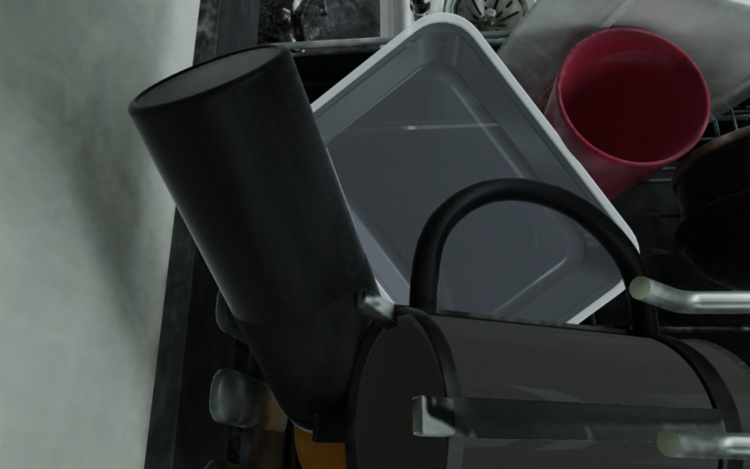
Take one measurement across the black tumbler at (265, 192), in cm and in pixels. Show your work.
Real size ≈ 15.4 cm
Edge pixels: (199, 63), (353, 362)
Size in the image = √((353 − 199)² + (362 − 63)²) = 336 px
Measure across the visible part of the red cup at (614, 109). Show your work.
Real size ≈ 8.0 cm
Edge pixels: (565, 145), (689, 57)
Size in the image = √((689 − 565)² + (145 − 57)²) = 152 px
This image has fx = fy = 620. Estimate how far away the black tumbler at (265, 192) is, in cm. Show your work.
Distance from the camera = focal length × real size ÷ size in the image = 620 × 15.4 ÷ 336 = 28.4 cm
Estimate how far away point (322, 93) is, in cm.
42.7
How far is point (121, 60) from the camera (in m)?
0.351
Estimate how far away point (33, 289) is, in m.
0.263
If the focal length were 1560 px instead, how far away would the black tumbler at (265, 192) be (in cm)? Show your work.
Distance from the camera = focal length × real size ÷ size in the image = 1560 × 15.4 ÷ 336 = 71.5 cm
